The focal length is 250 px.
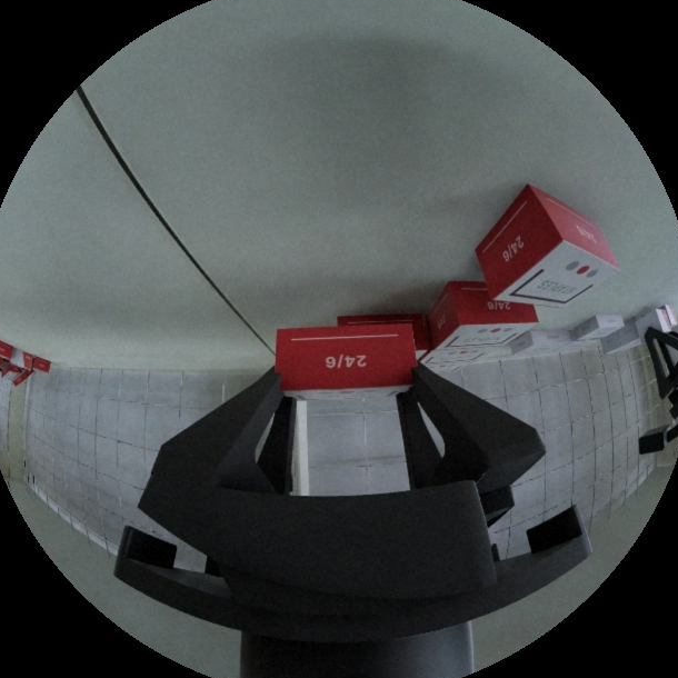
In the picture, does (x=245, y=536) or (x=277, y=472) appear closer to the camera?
(x=245, y=536)

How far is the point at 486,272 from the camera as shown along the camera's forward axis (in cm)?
8.3

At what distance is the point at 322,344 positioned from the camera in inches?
3.63

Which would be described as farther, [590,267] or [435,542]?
[590,267]

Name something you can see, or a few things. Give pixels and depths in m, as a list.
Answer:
- red box (359, 348): 0.091 m

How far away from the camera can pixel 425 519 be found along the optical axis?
0.03 m

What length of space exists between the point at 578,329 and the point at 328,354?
271mm

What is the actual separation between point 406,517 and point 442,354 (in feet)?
0.43

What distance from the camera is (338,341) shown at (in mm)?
92

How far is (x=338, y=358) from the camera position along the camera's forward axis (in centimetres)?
9.0

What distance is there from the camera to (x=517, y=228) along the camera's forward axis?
62mm

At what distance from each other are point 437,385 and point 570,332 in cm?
25.2

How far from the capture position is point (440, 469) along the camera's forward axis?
0.06 m

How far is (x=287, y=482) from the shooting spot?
0.289ft

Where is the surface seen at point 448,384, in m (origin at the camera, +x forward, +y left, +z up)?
(0.073, -0.035, -0.014)

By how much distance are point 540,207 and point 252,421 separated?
0.10 meters

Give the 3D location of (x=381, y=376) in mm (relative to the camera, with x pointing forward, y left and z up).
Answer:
(88, -15, -13)

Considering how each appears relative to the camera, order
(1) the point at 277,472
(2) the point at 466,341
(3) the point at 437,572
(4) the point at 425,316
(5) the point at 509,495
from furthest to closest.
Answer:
(4) the point at 425,316 → (2) the point at 466,341 → (1) the point at 277,472 → (5) the point at 509,495 → (3) the point at 437,572
